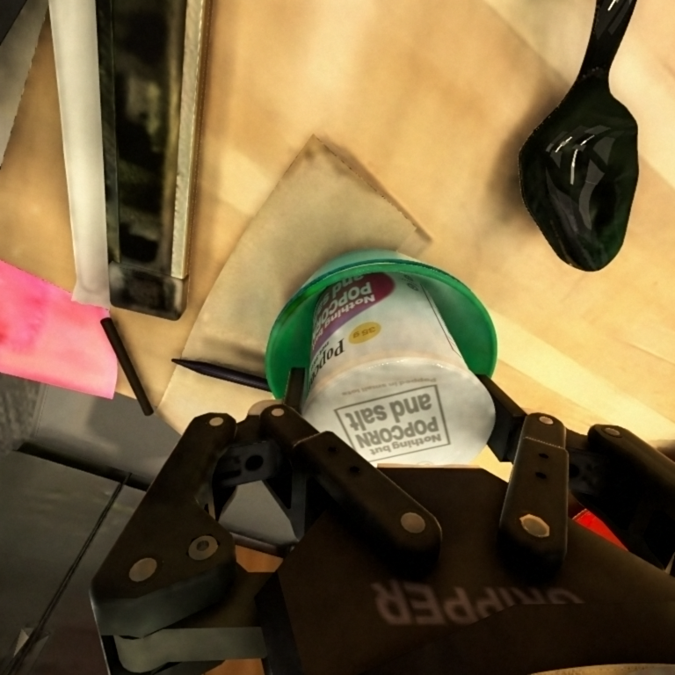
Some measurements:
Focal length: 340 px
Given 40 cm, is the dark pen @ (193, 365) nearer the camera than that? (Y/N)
Y

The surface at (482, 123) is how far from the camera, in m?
0.167

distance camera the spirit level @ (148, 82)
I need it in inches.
5.7

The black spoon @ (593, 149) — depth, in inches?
6.7

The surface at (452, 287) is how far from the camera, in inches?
6.0

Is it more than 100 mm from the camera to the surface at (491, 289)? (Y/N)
Y

